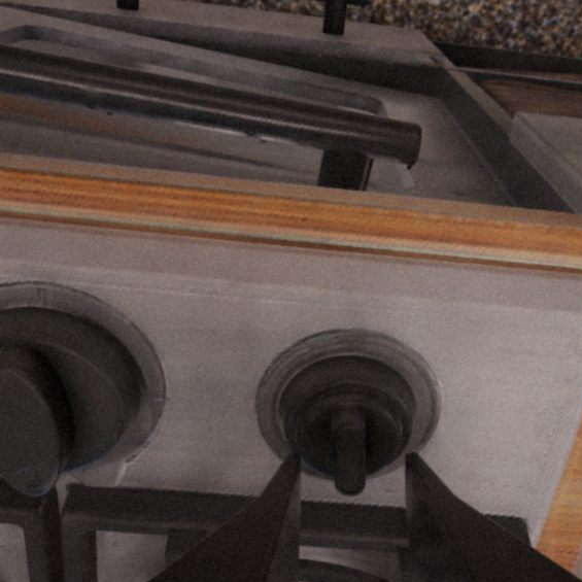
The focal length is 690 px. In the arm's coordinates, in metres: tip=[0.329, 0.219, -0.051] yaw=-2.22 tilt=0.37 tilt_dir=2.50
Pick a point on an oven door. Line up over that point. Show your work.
Oven door: at (107, 9)
Going straight down, the gripper lands at: (352, 456)
Offset right in the picture ≈ -0.165 m
Offset up in the picture ≈ 0.070 m
Picture right, in the arm's axes = (cos(yaw), sin(yaw)) = (cos(-2.22), sin(-2.22)) = (-0.605, -0.797)
Picture up, in the arm's axes = (-sin(yaw), cos(yaw)) = (0.797, -0.605)
Move = offset right × picture right + offset up × picture up = -0.165 × (-0.605, -0.797) + 0.070 × (0.797, -0.605) = (0.156, 0.089) m
Goal = tip + move = (0.329, 0.219) + (0.156, 0.089) = (0.485, 0.308) m
Length of the move = √(0.156² + 0.089²) = 0.180 m
Lined up to begin with (within 0.02 m)? 0.180 ≥ 0.02, so no
